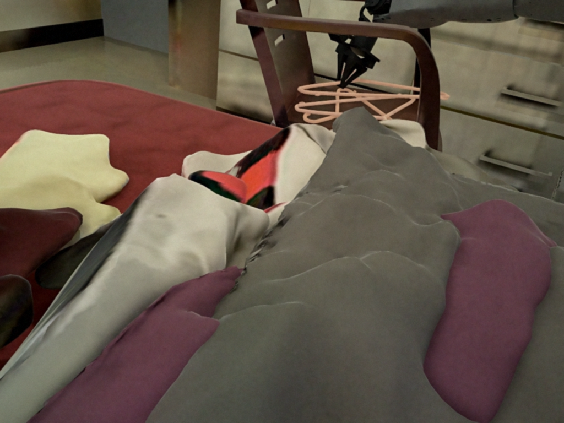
the grey garment near (514, 276) depth estimate: 11.3 in.
depth of point (154, 356): 7.5 in.
camera depth of the peach hanger near (305, 87): 48.1 in.
distance between the peach hanger near (305, 87) and the grey garment near (514, 276): 39.2 in.
3D dist point (530, 362) to point (435, 415): 2.6 in.
distance from camera to point (530, 362): 9.3 in.
